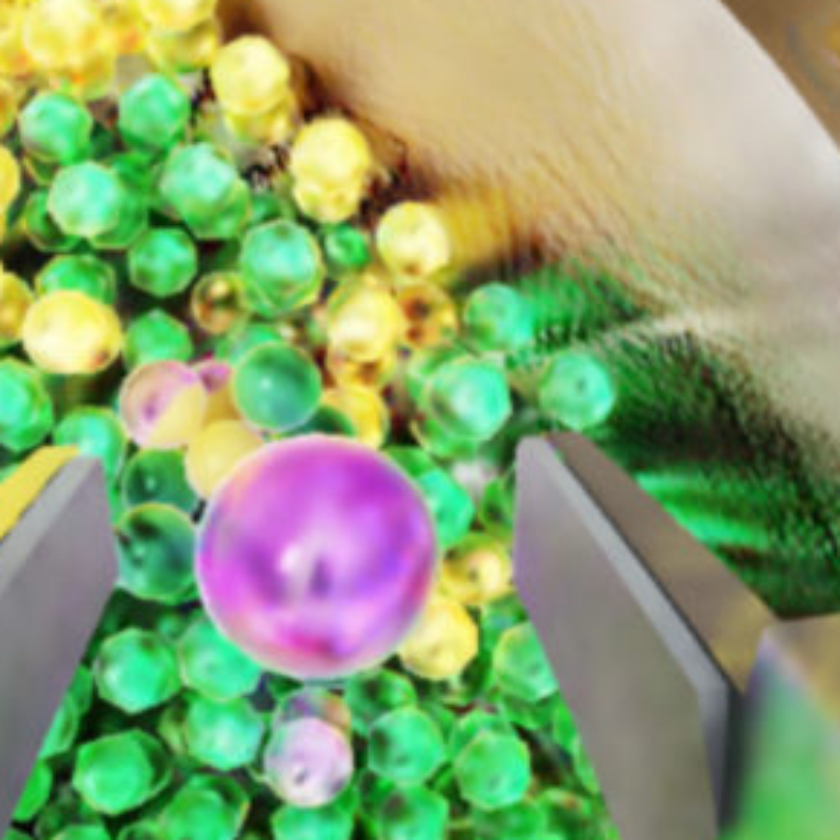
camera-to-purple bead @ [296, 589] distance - 3.0 inches
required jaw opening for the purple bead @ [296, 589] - 1.1 inches
